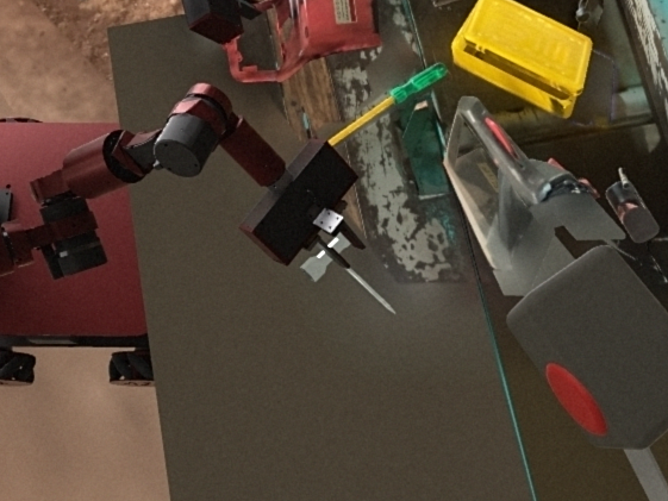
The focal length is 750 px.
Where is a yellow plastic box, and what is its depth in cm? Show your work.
Location: (554, 54)
Edge pixels: (464, 22), (583, 82)
Size in pixels = √((583 - 464)² + (82 - 22)²) = 133 px
True size ≈ 20.2 cm
Depth = focal length × true size / size in pixels = 750 × 20.2 / 133 = 113.9 cm
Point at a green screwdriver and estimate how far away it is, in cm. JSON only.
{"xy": [431, 71], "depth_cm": 117.7}
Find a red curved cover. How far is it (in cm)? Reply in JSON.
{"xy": [336, 6], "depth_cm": 108.6}
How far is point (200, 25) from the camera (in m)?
1.031
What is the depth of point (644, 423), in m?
0.925
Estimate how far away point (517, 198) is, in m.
1.048
